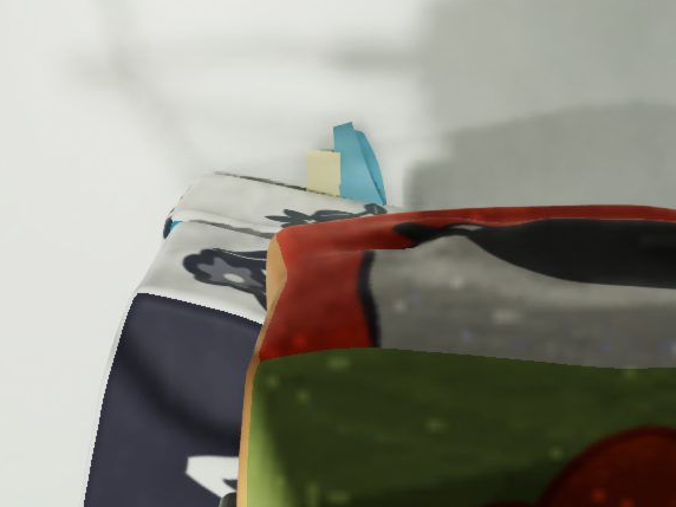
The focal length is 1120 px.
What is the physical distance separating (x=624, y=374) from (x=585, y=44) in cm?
28.7

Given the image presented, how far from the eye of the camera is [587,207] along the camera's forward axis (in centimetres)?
19.2

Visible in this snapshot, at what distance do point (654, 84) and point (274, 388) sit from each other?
306 millimetres

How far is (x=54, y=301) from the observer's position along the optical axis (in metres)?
0.417

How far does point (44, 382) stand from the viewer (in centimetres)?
42.5

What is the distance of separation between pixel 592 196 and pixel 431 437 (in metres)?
0.298

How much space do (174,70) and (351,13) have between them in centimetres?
6.5

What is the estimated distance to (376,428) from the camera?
0.398ft

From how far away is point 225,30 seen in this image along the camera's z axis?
0.392 m

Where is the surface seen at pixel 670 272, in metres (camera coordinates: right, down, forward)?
(0.045, 0.003, 0.151)

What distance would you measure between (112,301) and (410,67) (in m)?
0.139

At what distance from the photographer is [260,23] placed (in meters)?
0.391

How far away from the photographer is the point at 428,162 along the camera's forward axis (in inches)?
15.85

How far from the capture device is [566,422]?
4.79 inches

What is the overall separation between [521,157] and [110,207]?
0.150 metres

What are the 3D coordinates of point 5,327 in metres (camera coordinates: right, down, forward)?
(-0.126, 0.028, 0.419)

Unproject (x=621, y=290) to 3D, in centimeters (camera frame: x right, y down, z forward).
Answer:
(3.5, 0.5, 14.1)

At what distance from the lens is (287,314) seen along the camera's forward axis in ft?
0.441
